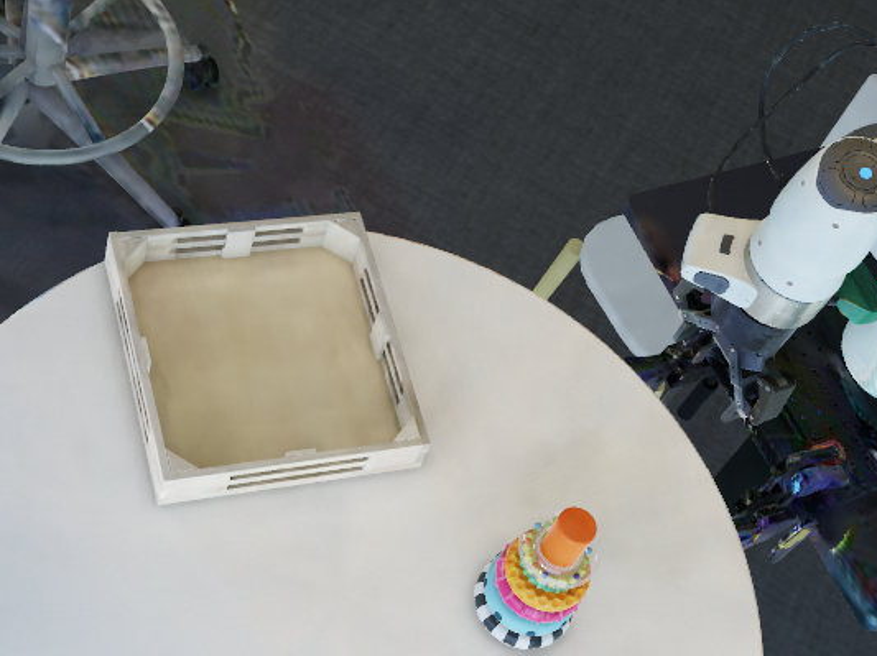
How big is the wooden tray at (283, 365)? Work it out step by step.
True span ≈ 28.7 cm
Edge pixels: (128, 369), (396, 330)
Span in the image = √((396 − 128)² + (369 − 330)²) = 271 px
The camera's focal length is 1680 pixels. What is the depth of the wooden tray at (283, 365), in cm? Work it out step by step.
Depth = focal length × true span / span in the image = 1680 × 28.7 / 271 = 177.9 cm
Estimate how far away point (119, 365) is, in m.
1.77
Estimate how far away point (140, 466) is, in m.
1.71
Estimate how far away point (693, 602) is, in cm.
181.5
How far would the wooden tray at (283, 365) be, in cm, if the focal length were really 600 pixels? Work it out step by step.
Depth = focal length × true span / span in the image = 600 × 28.7 / 271 = 63.5 cm
